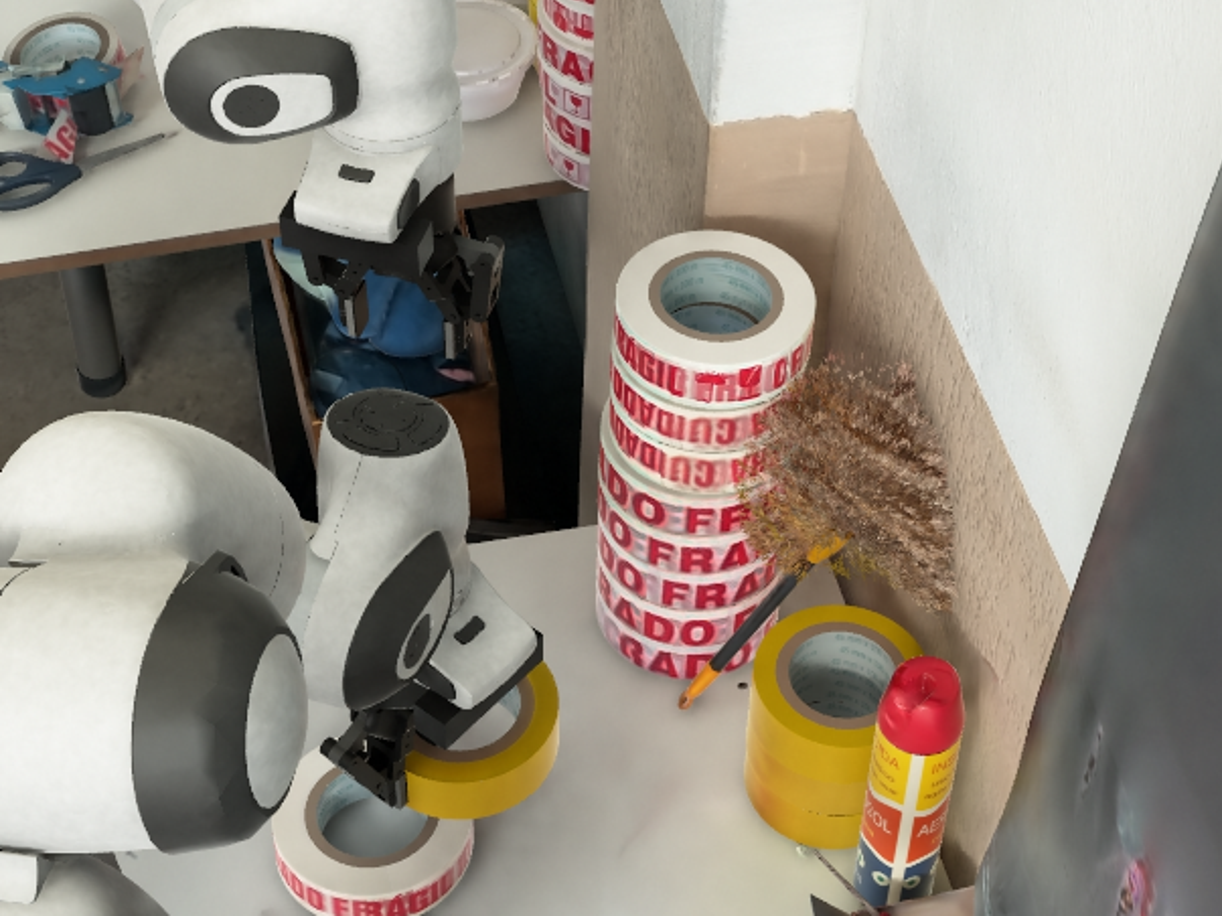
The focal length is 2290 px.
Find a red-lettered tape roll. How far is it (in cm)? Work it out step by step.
Location: (677, 558)
Edges: (597, 503), (741, 567)
Span in pixels = sqrt((741 - 597)^2 + (567 - 503)^2) = 158 px
True span ≈ 11.8 cm
Distance from the camera = focal length * true span / span in pixels = 2290 * 11.8 / 158 = 171.0 cm
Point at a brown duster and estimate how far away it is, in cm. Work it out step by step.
Location: (858, 473)
Edges: (739, 522), (956, 575)
Span in pixels = sqrt((956 - 739)^2 + (575 - 522)^2) = 223 px
True span ≈ 15.6 cm
Distance from the camera = focal length * true span / span in pixels = 2290 * 15.6 / 223 = 160.2 cm
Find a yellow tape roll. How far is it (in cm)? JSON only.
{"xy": [793, 728], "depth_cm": 160.2}
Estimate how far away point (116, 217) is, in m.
2.101
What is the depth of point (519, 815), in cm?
168.2
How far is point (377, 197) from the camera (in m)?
1.381
